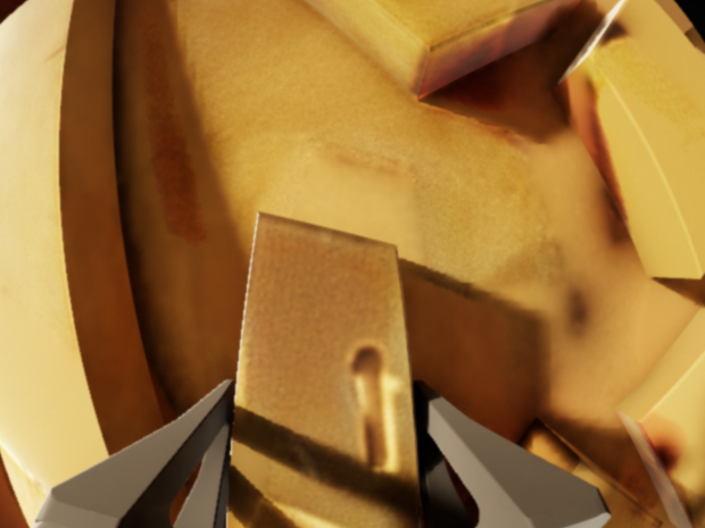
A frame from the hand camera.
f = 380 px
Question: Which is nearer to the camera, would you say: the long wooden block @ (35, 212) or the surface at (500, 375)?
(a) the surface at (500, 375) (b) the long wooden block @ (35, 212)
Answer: (b) the long wooden block @ (35, 212)

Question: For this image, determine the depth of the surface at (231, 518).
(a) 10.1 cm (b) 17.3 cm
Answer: (a) 10.1 cm

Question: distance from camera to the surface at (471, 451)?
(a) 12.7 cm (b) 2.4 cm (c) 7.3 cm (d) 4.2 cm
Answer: (c) 7.3 cm

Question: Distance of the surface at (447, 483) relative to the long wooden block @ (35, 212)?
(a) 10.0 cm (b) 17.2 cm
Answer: (b) 17.2 cm

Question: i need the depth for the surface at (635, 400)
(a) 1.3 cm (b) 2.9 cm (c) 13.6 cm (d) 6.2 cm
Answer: (c) 13.6 cm

